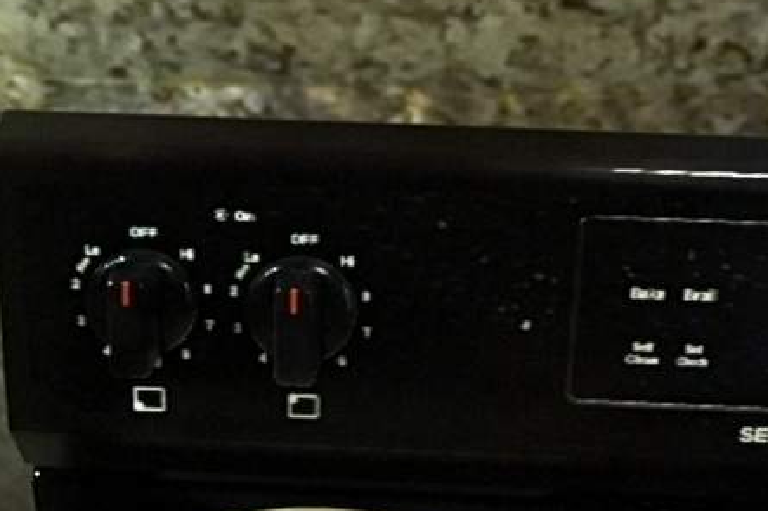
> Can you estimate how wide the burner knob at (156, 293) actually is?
5.0 cm.
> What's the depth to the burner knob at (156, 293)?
67.3 cm.
